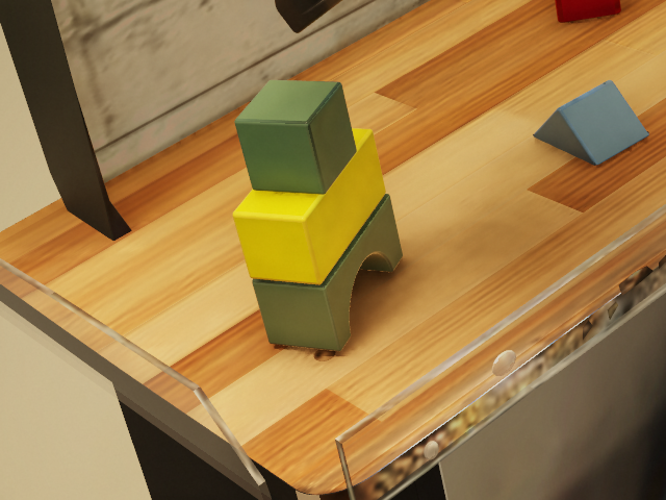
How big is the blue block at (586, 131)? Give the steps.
Physical span: about 3.4 cm
Opposite edges: (557, 148), (630, 106)
Span in pixels = sqrt((630 - 557)^2 + (148 - 106)^2) = 84 px
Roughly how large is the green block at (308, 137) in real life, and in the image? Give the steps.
Physical span: about 4.2 cm
Opposite edges: (238, 137), (353, 137)
Span in pixels = 353 - 238 = 115 px
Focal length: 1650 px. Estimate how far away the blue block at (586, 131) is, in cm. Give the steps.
Distance = focal length * physical span / span in pixels = 1650 * 3.4 / 84 = 66.8 cm
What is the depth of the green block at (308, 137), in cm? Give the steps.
Distance = focal length * physical span / span in pixels = 1650 * 4.2 / 115 = 60.3 cm
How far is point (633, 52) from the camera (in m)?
0.73
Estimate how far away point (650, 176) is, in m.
0.65
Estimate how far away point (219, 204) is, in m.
0.70
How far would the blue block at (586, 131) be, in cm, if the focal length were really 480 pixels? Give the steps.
Distance = focal length * physical span / span in pixels = 480 * 3.4 / 84 = 19.4 cm
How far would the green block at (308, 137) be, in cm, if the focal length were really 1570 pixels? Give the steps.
Distance = focal length * physical span / span in pixels = 1570 * 4.2 / 115 = 57.3 cm
